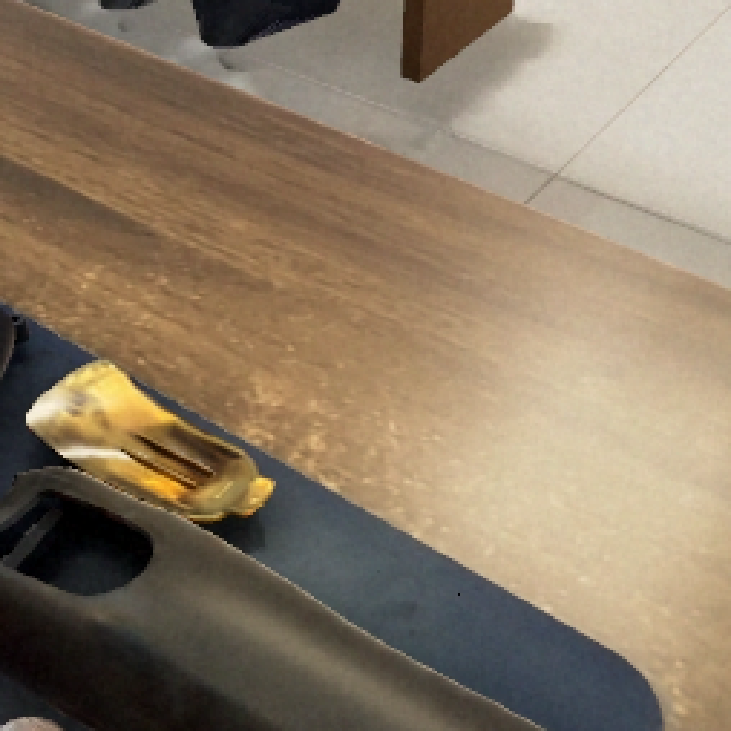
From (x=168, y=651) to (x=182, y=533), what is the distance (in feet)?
0.10

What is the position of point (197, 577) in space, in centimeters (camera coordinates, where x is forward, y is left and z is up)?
(22.6, 3.1, -3.9)

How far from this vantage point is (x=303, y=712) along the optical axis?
8.20 inches

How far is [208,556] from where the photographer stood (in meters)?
0.23

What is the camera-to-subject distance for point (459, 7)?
1.86 m

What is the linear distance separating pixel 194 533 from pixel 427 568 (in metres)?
0.05

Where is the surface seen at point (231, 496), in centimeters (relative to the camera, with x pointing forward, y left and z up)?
(26.1, 2.9, -2.8)

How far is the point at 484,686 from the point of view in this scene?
0.774 ft

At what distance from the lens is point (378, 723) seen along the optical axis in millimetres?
207

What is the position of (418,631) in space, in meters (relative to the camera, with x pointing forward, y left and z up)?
(0.245, -0.011, -0.053)

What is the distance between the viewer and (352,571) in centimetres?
25.5

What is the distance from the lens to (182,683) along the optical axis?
0.21 metres

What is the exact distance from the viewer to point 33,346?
0.30m

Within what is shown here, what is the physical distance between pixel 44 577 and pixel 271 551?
48 mm

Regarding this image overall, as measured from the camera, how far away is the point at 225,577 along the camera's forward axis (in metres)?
0.23
